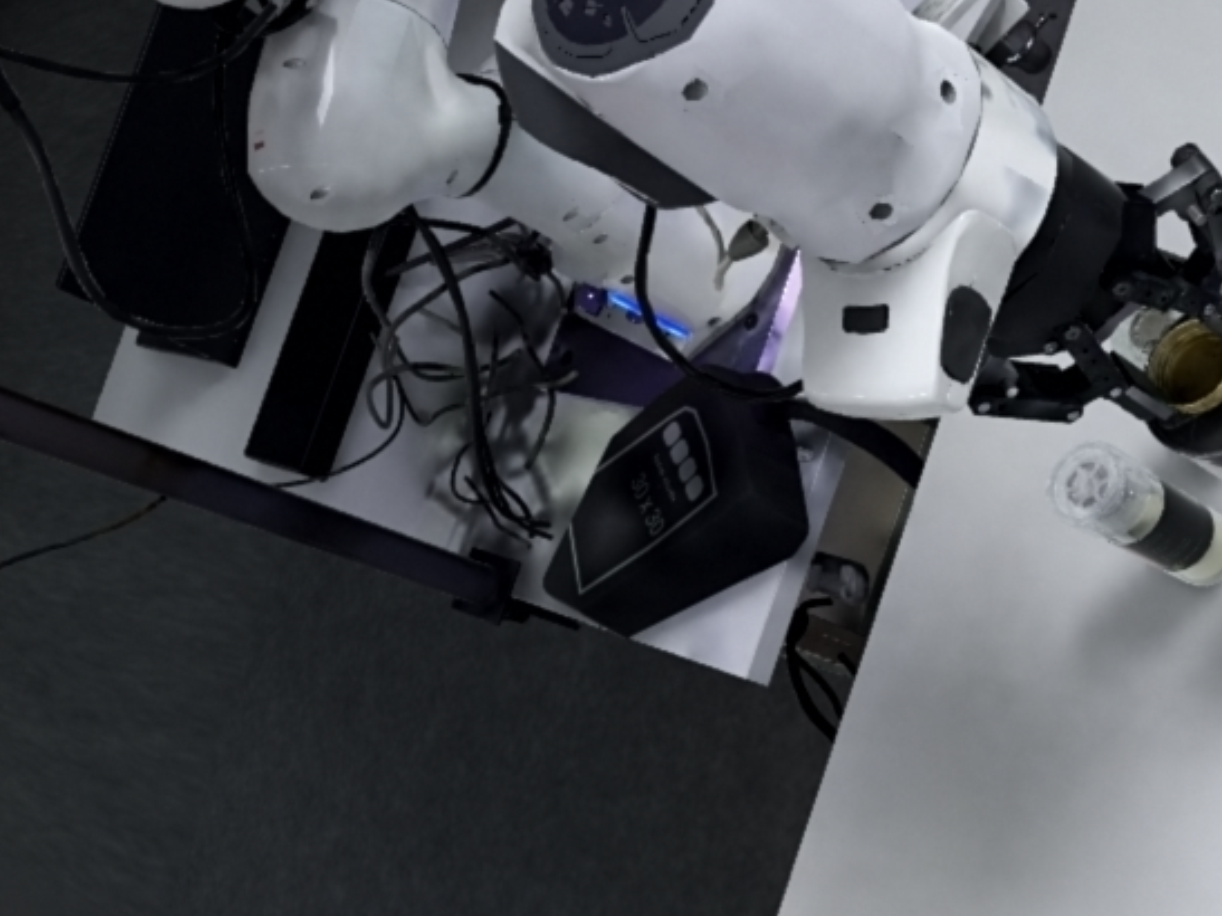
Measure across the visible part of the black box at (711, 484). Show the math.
Actual size ≈ 14.9 cm
Endpoints: (661, 394), (759, 571)
Size in pixels = √((759 - 661)² + (571 - 394)²) = 202 px
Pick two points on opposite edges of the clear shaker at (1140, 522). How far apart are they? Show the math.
Actual size ≈ 4.3 cm
Endpoints: (1126, 551), (1163, 478)
Size in pixels = √((1163 - 1126)² + (551 - 478)²) = 82 px
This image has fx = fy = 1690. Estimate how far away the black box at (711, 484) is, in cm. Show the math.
Depth = focal length × actual size / size in pixels = 1690 × 14.9 / 202 = 124.7 cm
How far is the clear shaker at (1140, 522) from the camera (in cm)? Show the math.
Depth = focal length × actual size / size in pixels = 1690 × 4.3 / 82 = 88.6 cm
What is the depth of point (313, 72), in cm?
100.3
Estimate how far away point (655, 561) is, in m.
1.174
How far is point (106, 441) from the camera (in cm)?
115.7
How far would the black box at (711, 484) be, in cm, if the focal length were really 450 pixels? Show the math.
Depth = focal length × actual size / size in pixels = 450 × 14.9 / 202 = 33.2 cm
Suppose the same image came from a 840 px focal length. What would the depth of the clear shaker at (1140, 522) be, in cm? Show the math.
Depth = focal length × actual size / size in pixels = 840 × 4.3 / 82 = 44.0 cm
